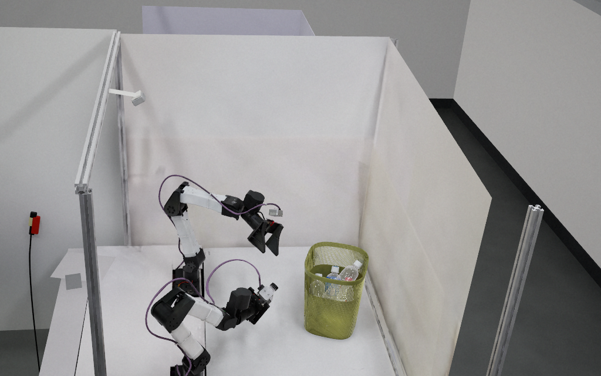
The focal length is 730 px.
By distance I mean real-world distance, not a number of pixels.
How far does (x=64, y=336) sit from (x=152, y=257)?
1.992 feet

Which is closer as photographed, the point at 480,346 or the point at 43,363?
the point at 43,363

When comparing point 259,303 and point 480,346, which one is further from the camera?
point 480,346

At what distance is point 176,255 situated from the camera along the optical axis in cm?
330.6

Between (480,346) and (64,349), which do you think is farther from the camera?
(480,346)

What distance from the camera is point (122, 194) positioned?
3211 mm

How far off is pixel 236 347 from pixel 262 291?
0.985 ft

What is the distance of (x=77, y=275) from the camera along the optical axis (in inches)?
122.80

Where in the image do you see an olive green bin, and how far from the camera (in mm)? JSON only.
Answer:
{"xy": [328, 313], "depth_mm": 2812}

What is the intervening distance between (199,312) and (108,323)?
1.993ft

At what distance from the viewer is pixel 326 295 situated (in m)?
2.767

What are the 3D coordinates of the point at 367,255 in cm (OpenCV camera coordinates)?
(26.3, 26.5, 287.6)

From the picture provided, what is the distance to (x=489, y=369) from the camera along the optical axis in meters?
2.157

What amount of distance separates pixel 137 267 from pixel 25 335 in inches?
43.69

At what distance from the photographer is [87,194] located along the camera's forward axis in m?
1.819

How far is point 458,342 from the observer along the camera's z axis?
4081 millimetres

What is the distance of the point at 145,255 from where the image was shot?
328.5 cm

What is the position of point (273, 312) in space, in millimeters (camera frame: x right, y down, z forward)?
(-112, 510, 3000)
